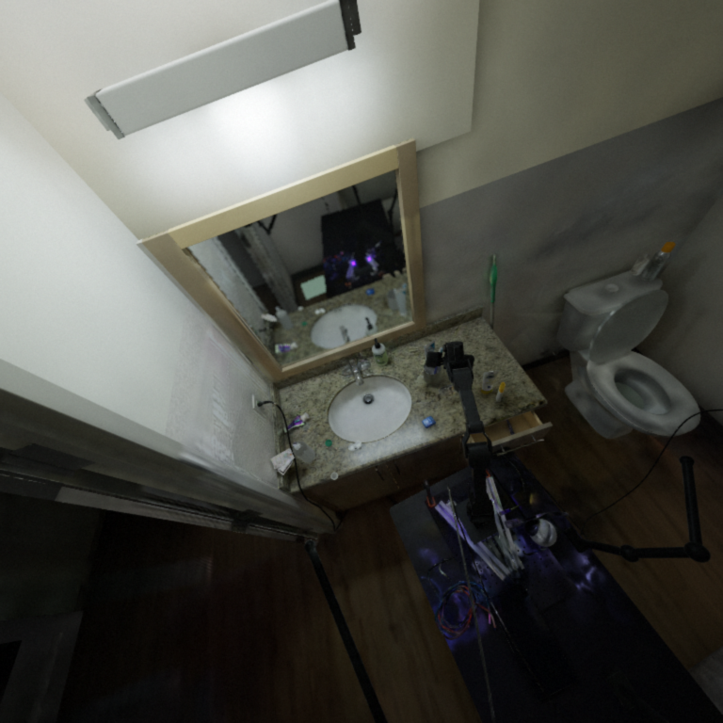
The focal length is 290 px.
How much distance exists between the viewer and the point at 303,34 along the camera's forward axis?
591mm

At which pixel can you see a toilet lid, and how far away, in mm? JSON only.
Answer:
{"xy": [617, 330], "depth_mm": 1536}

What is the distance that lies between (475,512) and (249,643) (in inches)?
65.25

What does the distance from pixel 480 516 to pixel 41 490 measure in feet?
3.96

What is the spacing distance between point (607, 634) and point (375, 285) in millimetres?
1418

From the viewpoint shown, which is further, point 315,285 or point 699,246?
point 699,246

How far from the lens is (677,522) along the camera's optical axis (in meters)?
1.57

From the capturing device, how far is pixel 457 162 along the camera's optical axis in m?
0.95

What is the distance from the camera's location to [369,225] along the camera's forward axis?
103.6cm

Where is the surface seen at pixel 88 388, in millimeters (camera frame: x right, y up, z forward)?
(-534, -53, 573)

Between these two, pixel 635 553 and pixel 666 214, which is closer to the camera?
pixel 635 553

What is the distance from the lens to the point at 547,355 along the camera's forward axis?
215.4 cm

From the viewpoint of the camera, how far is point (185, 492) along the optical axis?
2.911 ft

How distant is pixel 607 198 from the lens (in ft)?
3.98

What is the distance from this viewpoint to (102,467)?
2.173 feet

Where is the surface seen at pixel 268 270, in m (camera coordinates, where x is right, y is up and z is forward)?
(-0.339, 0.332, 1.069)

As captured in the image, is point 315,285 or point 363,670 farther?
point 315,285

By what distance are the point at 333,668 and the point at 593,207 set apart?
8.389 feet
